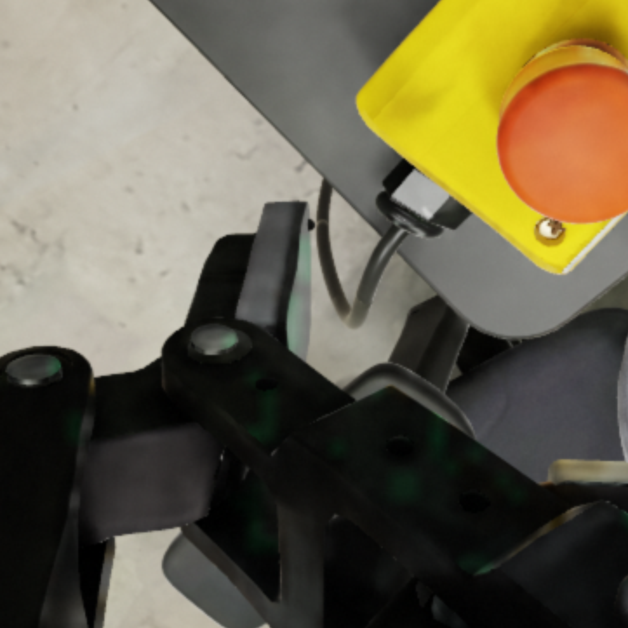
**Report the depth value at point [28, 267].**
around 49.5 in

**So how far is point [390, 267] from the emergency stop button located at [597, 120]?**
around 39.1 in

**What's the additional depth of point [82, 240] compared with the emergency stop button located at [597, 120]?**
around 40.1 in

